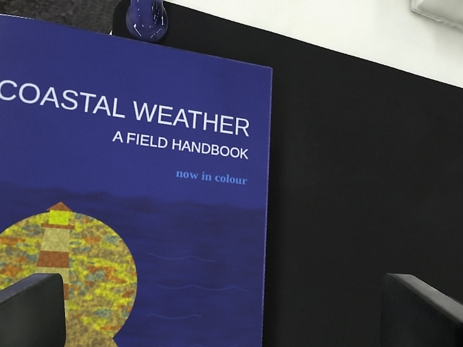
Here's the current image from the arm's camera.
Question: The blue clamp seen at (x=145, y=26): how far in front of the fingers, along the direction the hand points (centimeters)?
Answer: approx. 16.4 centimeters

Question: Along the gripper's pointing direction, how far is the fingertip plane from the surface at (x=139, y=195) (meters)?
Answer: approx. 0.102 meters

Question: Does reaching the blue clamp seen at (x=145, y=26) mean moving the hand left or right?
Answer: left

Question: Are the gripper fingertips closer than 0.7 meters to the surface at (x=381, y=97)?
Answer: yes

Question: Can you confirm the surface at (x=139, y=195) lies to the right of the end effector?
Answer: no

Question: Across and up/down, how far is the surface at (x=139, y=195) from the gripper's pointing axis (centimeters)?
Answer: left 5.1 centimeters, then up 2.2 centimeters

